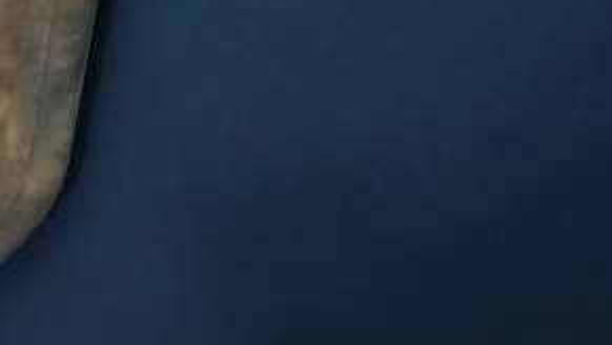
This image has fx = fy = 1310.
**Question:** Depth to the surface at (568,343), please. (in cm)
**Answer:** about 21 cm

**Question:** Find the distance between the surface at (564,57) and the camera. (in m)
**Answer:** about 0.19 m

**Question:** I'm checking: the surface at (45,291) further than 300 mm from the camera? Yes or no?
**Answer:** no

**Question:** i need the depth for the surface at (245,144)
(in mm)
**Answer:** about 194 mm

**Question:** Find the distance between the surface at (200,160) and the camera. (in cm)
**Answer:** about 20 cm

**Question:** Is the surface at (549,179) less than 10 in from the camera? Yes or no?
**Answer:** yes

